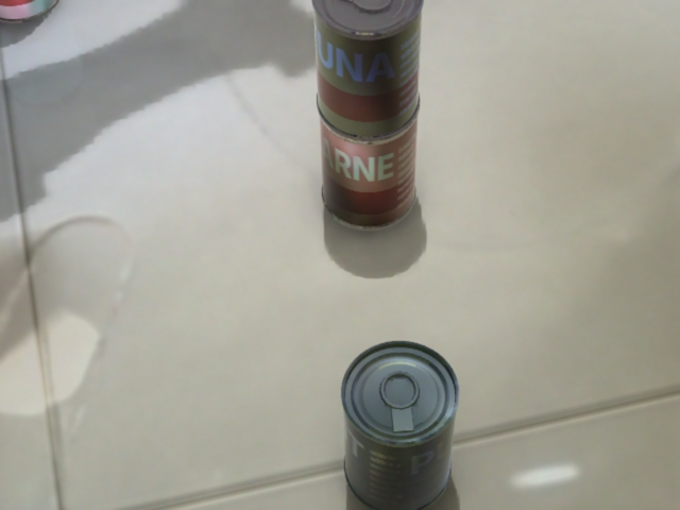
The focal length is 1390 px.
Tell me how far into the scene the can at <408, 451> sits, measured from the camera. Approximately 62.4 centimetres.
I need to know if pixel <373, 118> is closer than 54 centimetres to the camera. Nope.
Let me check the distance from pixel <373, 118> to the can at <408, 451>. Approximately 17.3 centimetres.
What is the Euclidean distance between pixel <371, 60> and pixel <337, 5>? Approximately 3.1 centimetres.
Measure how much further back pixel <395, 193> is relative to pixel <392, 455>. Approximately 13.0 centimetres.
